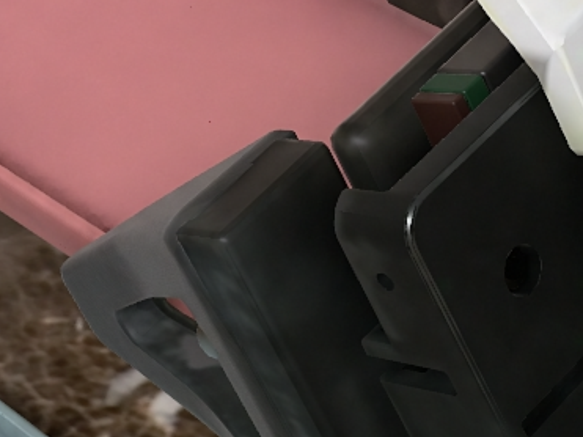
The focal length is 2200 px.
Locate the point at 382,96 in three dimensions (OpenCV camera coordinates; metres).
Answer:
(0.011, -0.014, 0.259)

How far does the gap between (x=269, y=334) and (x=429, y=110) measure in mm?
32

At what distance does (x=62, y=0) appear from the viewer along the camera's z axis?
1.224 ft

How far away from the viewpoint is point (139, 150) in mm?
350

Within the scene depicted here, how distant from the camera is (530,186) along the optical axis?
24.9 centimetres

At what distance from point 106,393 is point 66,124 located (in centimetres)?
5.6

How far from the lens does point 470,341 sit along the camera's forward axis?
9.65 inches

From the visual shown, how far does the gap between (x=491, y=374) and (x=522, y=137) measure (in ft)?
0.09

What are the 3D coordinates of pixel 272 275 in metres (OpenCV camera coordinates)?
(-0.002, 0.007, 0.253)

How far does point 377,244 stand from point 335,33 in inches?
4.97

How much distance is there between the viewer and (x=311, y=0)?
37.0 cm

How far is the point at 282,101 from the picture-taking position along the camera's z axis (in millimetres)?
355

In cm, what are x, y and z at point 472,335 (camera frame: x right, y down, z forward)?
(2.0, 1.3, 24.5)

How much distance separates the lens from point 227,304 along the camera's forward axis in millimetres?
256

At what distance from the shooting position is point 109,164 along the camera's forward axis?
1.142 ft

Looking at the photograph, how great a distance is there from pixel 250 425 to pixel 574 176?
72mm

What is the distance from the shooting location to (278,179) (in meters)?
0.25
